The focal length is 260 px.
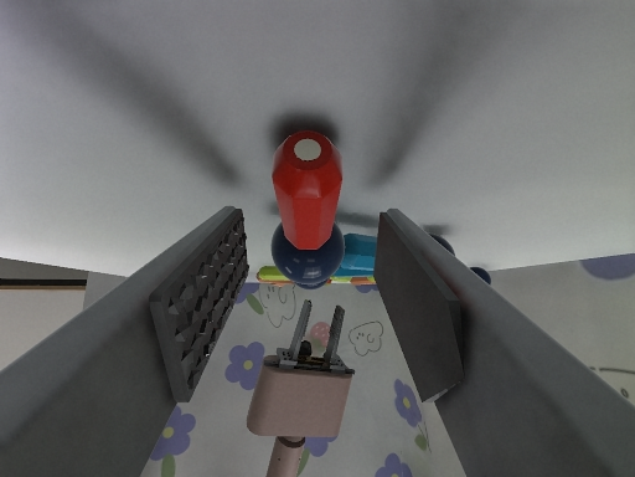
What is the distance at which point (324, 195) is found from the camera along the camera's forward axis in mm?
62

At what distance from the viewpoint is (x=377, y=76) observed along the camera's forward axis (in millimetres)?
49

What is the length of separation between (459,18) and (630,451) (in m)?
0.05

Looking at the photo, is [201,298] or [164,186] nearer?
[201,298]

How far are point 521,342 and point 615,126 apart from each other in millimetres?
69

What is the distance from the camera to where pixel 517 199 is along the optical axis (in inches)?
4.36

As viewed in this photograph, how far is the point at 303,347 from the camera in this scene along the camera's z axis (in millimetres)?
447

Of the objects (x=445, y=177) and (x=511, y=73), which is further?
(x=445, y=177)

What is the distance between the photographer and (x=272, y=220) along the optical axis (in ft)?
0.46

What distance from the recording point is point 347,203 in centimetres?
11.5

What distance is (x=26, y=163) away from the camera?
8.1cm

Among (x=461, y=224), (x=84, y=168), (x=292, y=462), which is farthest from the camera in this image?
(x=292, y=462)

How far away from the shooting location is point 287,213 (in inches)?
2.91

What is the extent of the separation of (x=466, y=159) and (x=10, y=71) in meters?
0.11

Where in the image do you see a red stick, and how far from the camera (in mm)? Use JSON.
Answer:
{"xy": [305, 190], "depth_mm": 60}

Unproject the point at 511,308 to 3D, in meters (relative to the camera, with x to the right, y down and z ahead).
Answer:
(0.028, 0.010, 0.038)

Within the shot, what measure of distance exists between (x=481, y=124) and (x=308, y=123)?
42 millimetres

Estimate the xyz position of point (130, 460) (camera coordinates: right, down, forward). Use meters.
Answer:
(-0.027, 0.032, 0.038)
